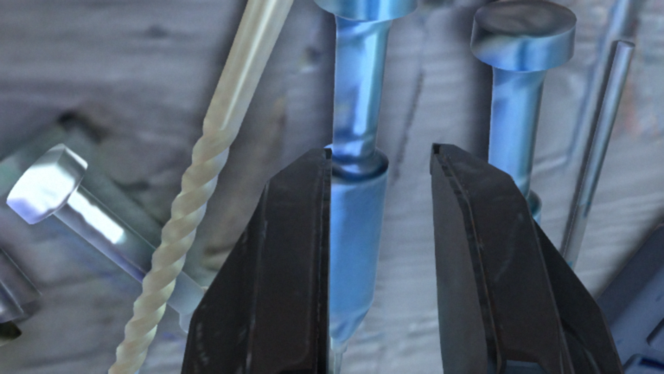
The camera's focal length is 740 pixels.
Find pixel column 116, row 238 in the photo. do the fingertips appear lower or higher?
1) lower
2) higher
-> 2
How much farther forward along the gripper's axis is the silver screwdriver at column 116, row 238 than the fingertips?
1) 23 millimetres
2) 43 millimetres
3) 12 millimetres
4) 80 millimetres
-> 3
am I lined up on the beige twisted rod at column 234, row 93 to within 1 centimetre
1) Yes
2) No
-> 2
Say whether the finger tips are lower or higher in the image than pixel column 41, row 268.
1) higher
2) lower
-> 1
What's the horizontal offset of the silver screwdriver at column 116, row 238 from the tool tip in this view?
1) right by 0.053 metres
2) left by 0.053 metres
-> 2
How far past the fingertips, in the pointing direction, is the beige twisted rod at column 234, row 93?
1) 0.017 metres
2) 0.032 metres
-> 1
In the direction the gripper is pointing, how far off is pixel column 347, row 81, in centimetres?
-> 1.5 centimetres
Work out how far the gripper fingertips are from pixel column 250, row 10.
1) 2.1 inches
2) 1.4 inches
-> 2
